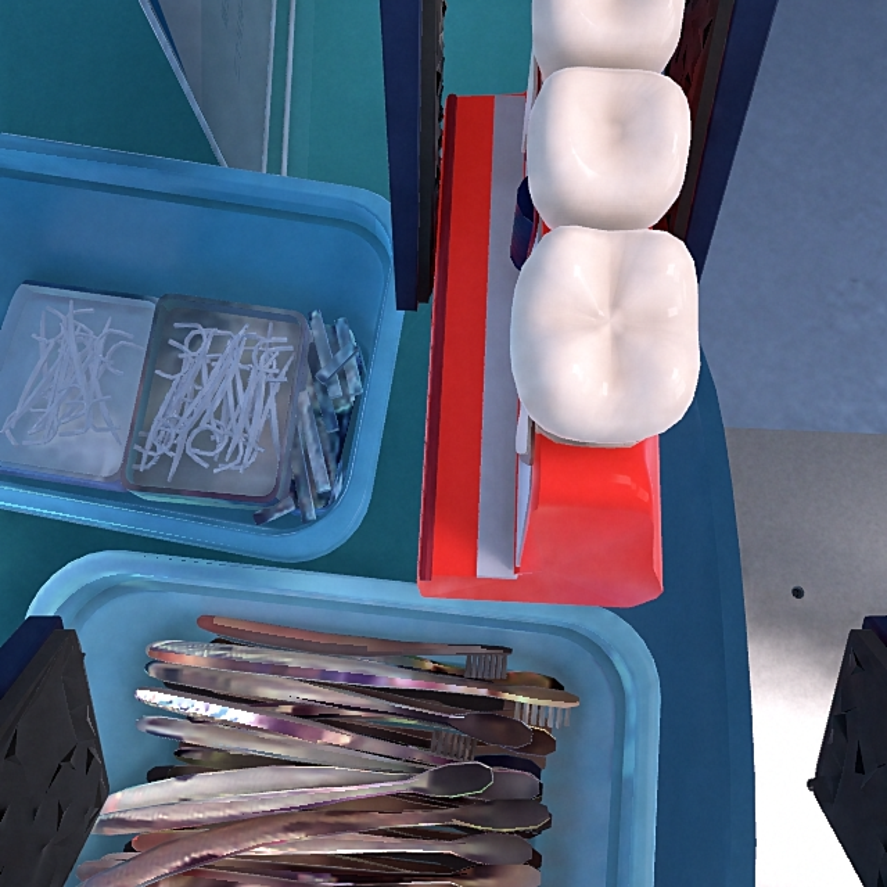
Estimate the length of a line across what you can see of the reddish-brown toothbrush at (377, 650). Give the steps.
Real size ~ 12.8 cm
Opposite edges: (211, 632), (506, 664)
Size in pixels = sqrt((506 - 211)**2 + (664 - 632)**2) = 297 px
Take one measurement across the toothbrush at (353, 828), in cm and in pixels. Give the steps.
Real size ~ 16.2 cm
Opposite edges: (120, 862), (540, 802)
Size in pixels = sqrt((540 - 120)**2 + (862 - 802)**2) = 424 px
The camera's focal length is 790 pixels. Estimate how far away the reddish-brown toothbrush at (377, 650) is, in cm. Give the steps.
Depth = focal length * real size / size in pixels = 790 * 12.8 / 297 = 34.0 cm
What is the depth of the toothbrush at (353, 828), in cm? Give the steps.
Depth = focal length * real size / size in pixels = 790 * 16.2 / 424 = 30.2 cm
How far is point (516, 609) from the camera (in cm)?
28.4
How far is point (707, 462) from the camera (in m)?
0.409
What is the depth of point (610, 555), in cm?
11.1
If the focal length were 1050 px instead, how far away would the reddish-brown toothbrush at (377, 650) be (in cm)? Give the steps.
Depth = focal length * real size / size in pixels = 1050 * 12.8 / 297 = 45.3 cm
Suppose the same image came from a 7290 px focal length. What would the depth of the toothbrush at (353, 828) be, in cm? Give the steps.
Depth = focal length * real size / size in pixels = 7290 * 16.2 / 424 = 278.5 cm
